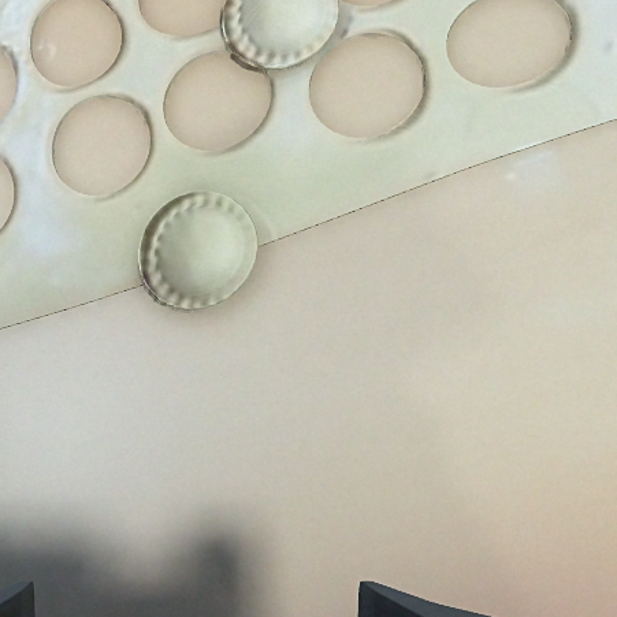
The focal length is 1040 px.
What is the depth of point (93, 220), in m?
0.411
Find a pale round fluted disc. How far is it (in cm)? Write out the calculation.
Position in the image: (215, 238)
Edges: (170, 306), (225, 195)
Size in the image = sqrt((225 - 170)**2 + (306 - 195)**2) = 124 px
True size ~ 4.7 cm
Distance from the camera = focal length * true size / size in the image = 1040 * 4.7 / 124 = 39.4 cm
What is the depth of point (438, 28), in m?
0.399
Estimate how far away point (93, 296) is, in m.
0.404
